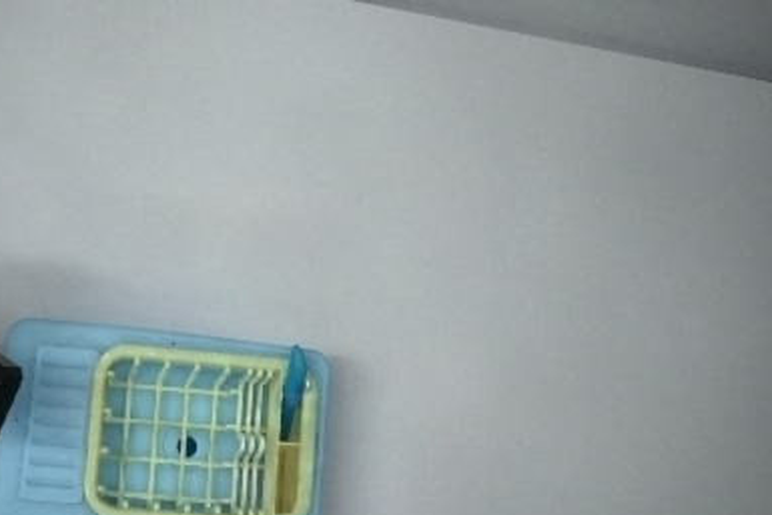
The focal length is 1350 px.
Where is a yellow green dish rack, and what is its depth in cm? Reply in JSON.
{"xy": [277, 501], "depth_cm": 113.3}
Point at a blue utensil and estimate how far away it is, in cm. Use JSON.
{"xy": [291, 381], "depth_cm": 110.6}
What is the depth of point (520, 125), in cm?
131.3
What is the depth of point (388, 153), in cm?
128.2
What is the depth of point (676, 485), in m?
1.263
